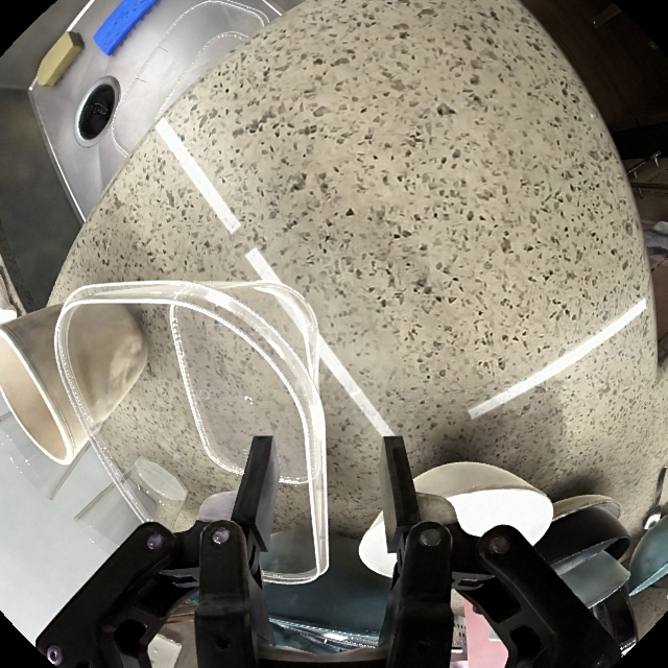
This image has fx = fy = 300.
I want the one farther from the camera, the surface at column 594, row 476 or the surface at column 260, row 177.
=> The surface at column 594, row 476, I'd say.
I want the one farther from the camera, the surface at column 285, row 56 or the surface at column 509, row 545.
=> The surface at column 285, row 56, I'd say.
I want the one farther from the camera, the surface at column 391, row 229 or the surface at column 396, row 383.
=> The surface at column 396, row 383, I'd say.
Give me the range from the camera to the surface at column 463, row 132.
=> 11.1 cm, roughly.
